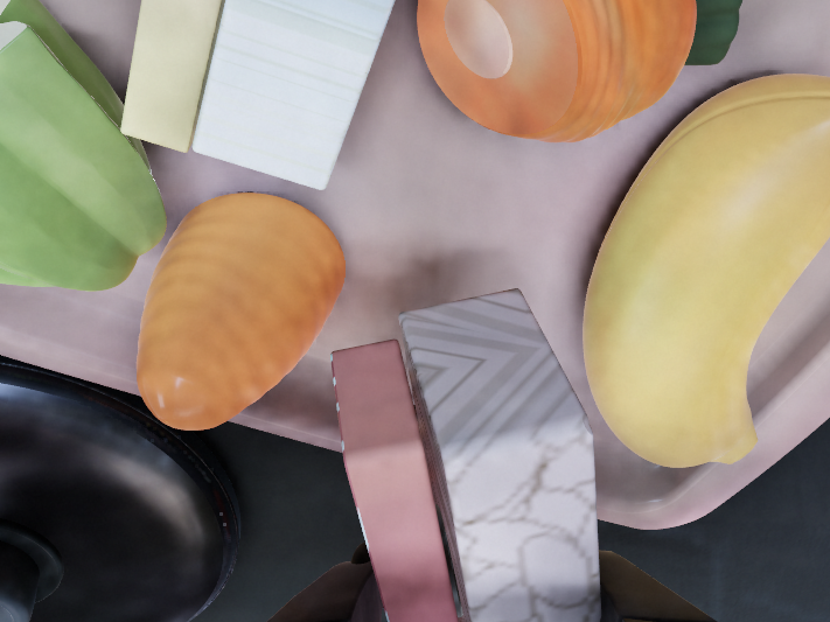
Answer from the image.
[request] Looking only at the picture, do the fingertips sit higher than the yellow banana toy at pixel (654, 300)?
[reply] no
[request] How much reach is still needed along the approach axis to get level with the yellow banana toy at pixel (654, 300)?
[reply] 14 millimeters
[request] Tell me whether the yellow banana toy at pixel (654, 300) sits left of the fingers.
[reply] no
